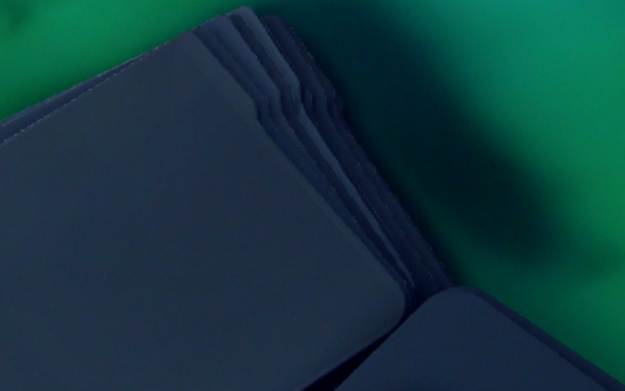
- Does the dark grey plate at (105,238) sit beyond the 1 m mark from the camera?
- no
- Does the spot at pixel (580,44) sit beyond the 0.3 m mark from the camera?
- yes
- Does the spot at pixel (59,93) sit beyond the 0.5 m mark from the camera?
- yes
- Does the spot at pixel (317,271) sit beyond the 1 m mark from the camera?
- no
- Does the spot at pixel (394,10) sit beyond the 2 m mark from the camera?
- no
